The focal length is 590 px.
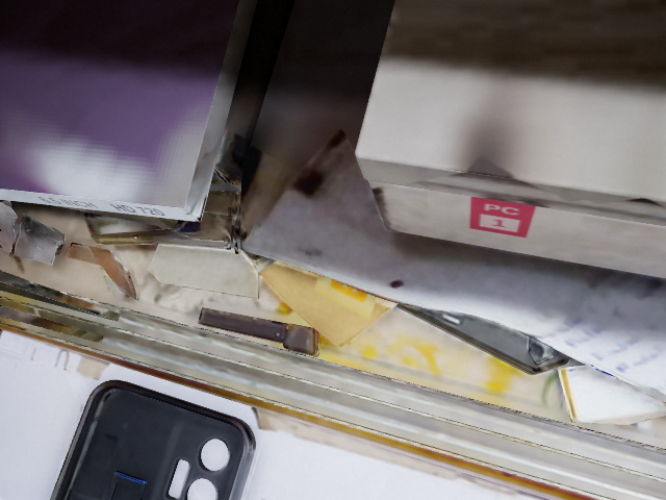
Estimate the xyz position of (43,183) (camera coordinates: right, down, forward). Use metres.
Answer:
(-0.111, -0.025, 0.227)

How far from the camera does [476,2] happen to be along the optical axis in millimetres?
158

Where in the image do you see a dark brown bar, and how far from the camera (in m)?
(247, 325), 0.245 m

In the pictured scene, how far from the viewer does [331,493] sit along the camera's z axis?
0.799ft

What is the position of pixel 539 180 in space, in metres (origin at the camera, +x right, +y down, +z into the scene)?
(0.049, -0.016, 0.140)

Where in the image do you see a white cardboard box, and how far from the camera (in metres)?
(594, 243), 0.169 metres

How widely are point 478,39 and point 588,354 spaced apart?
0.362 ft

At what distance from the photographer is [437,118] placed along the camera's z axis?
0.15 metres

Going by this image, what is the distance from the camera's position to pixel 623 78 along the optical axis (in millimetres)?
143

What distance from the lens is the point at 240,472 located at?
0.24 metres

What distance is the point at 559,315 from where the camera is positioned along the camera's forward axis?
0.645 ft

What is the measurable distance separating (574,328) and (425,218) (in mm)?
64

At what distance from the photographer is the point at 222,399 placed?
0.27 m

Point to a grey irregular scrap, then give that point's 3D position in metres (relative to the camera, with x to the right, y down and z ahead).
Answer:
(36,243), at (-0.132, -0.003, 0.262)

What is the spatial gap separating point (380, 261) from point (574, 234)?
0.225ft

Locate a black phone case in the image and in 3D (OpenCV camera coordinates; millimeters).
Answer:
(145, 431), at (-84, 82, 265)

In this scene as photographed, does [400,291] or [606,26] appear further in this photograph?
[400,291]

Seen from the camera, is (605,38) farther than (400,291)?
No

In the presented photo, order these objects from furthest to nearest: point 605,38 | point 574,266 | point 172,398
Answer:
point 172,398 > point 574,266 > point 605,38

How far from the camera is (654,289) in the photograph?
187mm

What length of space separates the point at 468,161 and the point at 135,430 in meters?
0.20
